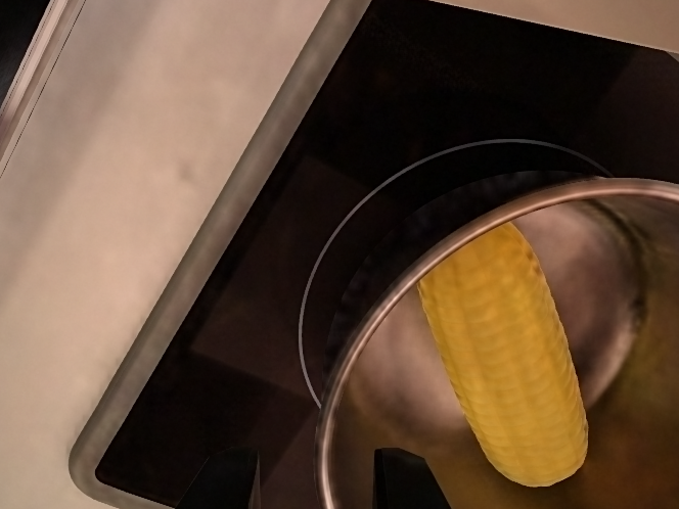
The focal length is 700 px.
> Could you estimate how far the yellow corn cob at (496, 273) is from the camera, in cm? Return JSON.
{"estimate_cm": 16.2}
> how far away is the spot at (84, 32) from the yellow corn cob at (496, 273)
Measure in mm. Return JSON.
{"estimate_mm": 108}
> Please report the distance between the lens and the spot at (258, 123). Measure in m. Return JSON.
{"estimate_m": 0.174}
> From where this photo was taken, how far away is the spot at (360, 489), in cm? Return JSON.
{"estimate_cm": 18.6}
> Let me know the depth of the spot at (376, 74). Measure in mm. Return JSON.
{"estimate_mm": 170}
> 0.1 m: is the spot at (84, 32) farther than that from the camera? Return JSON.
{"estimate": true}
